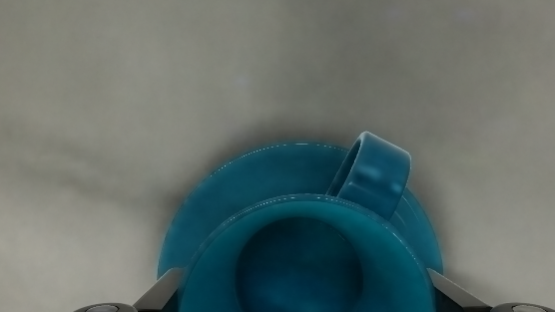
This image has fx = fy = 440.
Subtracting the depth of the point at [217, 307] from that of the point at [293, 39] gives 4 cm.
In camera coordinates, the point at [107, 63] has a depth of 16 cm.
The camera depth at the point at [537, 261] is 16 cm.
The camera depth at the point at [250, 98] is 16 cm.
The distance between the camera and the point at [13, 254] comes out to 16 cm.
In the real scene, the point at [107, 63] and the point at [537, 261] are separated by 17 cm, point to point.
